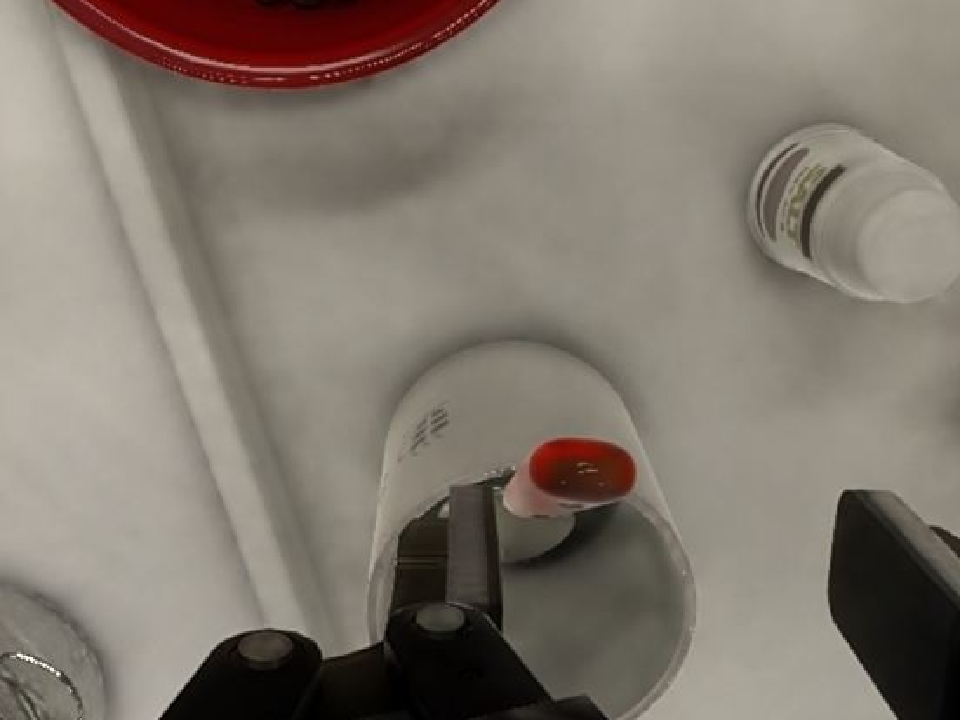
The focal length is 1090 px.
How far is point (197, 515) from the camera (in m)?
0.373
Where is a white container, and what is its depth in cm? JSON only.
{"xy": [851, 206], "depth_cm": 27.6}
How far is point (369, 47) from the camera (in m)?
0.270
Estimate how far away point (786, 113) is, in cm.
32.8
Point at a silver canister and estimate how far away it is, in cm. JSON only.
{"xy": [47, 701], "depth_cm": 34.6}
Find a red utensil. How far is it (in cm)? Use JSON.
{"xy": [574, 470], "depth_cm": 18.0}
